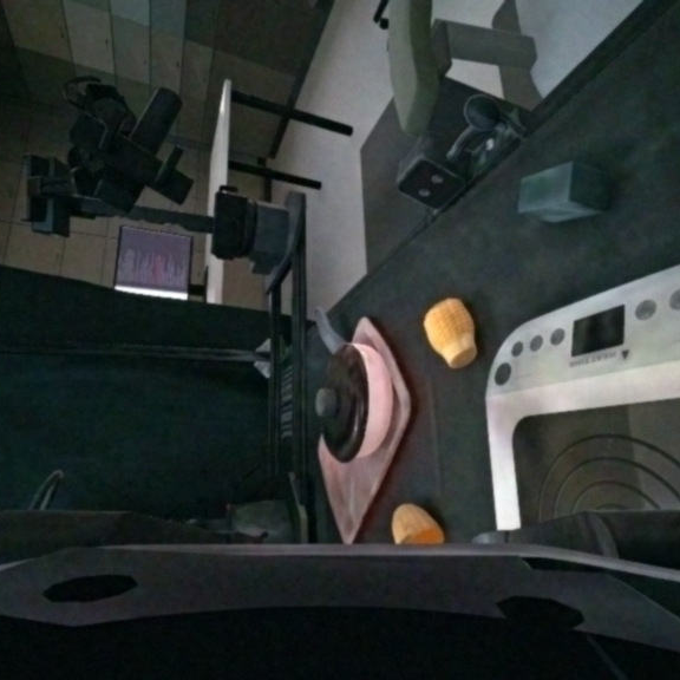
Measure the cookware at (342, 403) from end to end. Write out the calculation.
Actual size ≈ 11.2 cm
Opposite edges: (342, 346), (342, 462)
Apparent size = 462 − 346 = 116 px
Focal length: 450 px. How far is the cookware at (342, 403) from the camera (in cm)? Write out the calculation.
Depth = focal length × actual size / apparent size = 450 × 11.2 / 116 = 43.4 cm
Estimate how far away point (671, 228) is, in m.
0.21
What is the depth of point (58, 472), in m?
0.34
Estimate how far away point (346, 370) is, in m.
0.43
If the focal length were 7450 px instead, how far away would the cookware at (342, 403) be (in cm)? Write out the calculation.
Depth = focal length × actual size / apparent size = 7450 × 11.2 / 116 = 719.3 cm
